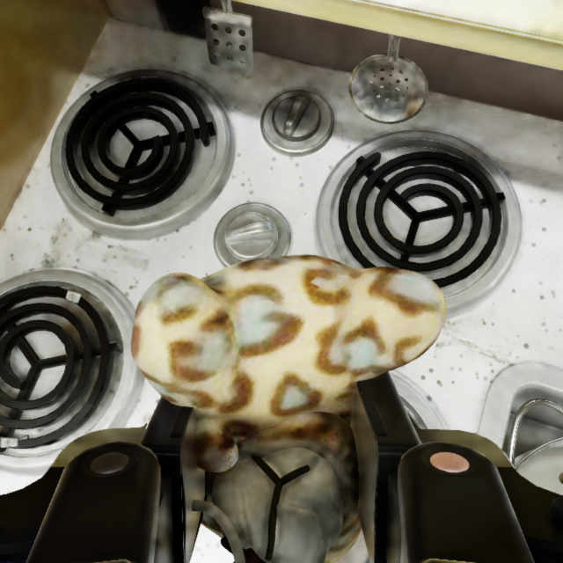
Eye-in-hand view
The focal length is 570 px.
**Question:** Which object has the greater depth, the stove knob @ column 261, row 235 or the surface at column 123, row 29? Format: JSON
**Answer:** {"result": "surface at column 123, row 29"}

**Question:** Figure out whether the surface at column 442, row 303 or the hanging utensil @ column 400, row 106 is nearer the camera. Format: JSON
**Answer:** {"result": "surface at column 442, row 303"}

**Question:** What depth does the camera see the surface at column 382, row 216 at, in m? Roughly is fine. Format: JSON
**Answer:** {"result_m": 0.37}

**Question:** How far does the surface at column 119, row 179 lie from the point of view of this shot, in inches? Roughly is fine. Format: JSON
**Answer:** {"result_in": 16}

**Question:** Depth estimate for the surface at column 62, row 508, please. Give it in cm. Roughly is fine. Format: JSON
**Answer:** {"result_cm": 6}

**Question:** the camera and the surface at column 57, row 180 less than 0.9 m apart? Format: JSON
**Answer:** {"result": true}

